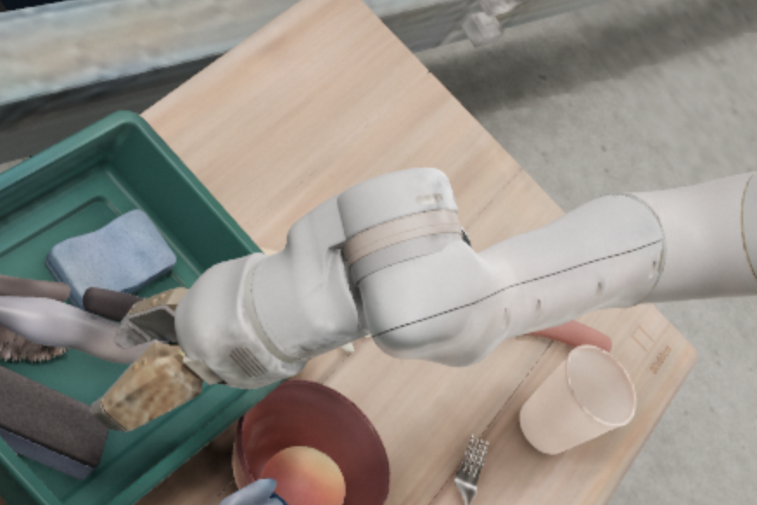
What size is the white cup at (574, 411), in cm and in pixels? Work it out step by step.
Physical span ≈ 12.0 cm
Endpoints: (537, 449), (622, 364)
Span in the image = √((622 − 537)² + (449 − 364)²) = 120 px
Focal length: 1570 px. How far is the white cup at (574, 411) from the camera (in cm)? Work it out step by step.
Distance from the camera = focal length × physical span ÷ span in the image = 1570 × 12.0 ÷ 120 = 157.0 cm
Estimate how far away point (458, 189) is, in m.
1.698
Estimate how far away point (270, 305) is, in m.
1.060
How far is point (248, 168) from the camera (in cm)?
153.1
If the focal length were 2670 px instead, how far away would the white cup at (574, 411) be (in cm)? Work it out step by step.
Distance from the camera = focal length × physical span ÷ span in the image = 2670 × 12.0 ÷ 120 = 267.0 cm
